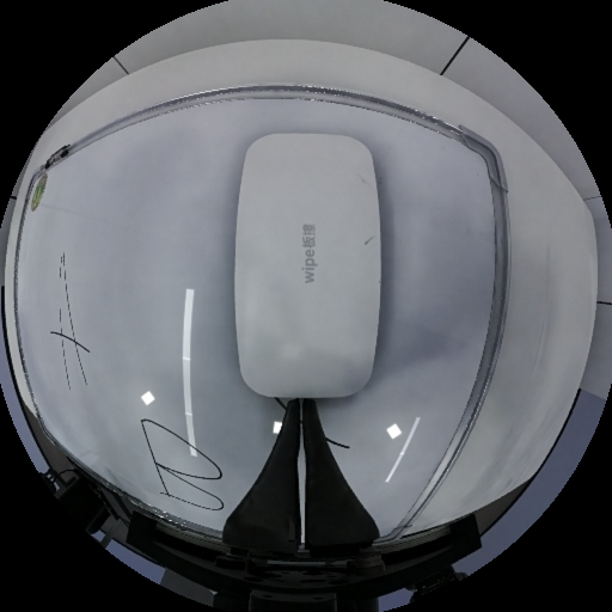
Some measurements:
Operator: Please verify whether the lens is less than 10 cm from the white eraser at pixel (293,218). Reply YES or NO.
Robot: YES
Operator: For the log: distance between the surface at (87,328) and the white eraser at pixel (293,218)? Round it.
Robot: 18 cm
Operator: What depth would a depth sensor at the camera report for the surface at (377,206)? Round it.
Robot: 8 cm
Operator: Judging from the image, how far is the surface at (225,280) from the surface at (377,206)? Round it.
Robot: 8 cm
Operator: How far off is the surface at (354,199) from the surface at (421,304)? Round it.
Robot: 7 cm
Operator: Next, the distance between the surface at (258,78) and the surface at (79,365). Round it.
Robot: 30 cm
Operator: What's the camera depth reading for the surface at (225,280)? Round it.
Robot: 11 cm
